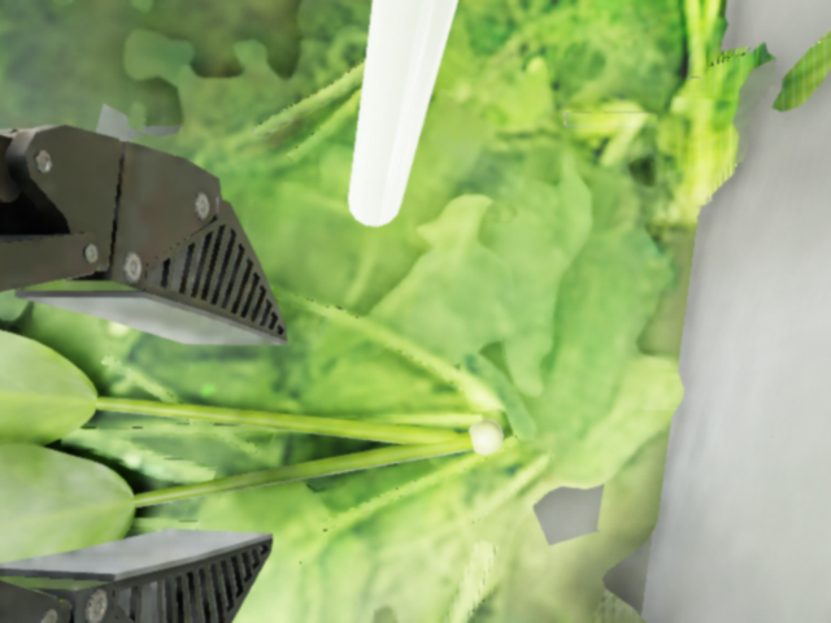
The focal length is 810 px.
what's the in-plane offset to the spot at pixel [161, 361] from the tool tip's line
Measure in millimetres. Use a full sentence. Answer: You point straight at the spot at pixel [161, 361] after moving 28 mm left and 21 mm up.
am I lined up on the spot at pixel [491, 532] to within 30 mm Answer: no
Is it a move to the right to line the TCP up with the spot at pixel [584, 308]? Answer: yes
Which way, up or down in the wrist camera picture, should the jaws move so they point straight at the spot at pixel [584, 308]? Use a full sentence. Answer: In the wrist camera frame, the gripper points at the spot at pixel [584, 308] by going up.
